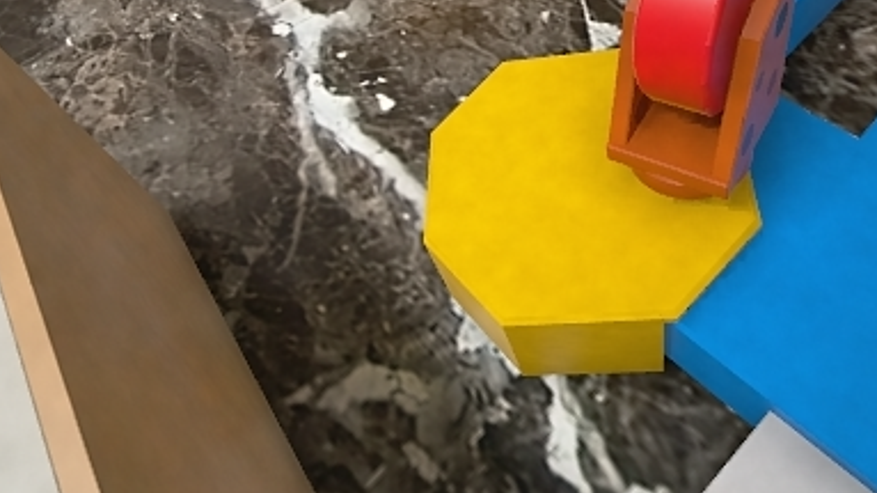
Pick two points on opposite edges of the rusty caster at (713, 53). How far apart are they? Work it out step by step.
Physical span ~ 2.4 cm
Edge pixels: (620, 39), (782, 64)
Apparent span = sqrt((782 - 620)**2 + (64 - 39)**2) = 164 px
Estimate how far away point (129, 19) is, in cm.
21.2
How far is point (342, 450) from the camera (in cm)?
12.9
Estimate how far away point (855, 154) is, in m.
0.12
